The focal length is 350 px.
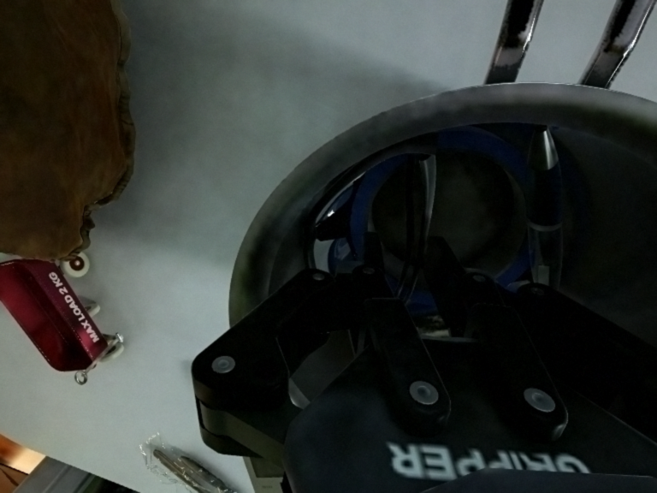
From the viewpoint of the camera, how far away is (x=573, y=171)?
0.568ft

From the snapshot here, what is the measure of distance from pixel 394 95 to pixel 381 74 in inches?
0.49

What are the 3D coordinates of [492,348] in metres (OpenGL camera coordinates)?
(0.042, -0.026, -0.090)

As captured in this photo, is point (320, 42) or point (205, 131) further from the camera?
point (205, 131)

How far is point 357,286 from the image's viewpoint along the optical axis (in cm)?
12.0

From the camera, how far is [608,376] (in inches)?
4.37

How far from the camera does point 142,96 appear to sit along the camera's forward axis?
0.216 m

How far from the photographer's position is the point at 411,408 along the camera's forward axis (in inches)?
2.82

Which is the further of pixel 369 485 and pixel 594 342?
pixel 594 342

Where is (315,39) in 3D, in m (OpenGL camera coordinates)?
(-0.007, 0.109, -0.184)

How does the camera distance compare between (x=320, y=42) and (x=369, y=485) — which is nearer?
(x=369, y=485)

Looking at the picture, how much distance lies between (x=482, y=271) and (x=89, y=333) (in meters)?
0.288

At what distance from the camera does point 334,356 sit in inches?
7.59

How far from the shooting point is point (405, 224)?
0.206m

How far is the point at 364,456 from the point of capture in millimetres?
68

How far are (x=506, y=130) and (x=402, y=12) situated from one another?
0.253ft

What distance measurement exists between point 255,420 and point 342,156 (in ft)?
0.231

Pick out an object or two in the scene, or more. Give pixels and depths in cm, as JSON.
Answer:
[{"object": "pen", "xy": [544, 240], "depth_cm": 14.0}]
